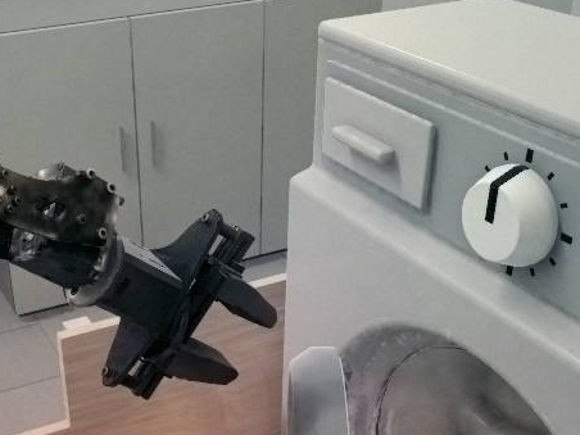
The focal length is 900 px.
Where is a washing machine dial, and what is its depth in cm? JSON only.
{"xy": [520, 229], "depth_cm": 41.0}
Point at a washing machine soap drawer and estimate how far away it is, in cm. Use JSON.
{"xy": [389, 145], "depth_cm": 50.6}
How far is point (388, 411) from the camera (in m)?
0.63
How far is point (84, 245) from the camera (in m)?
0.39
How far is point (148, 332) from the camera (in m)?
0.43
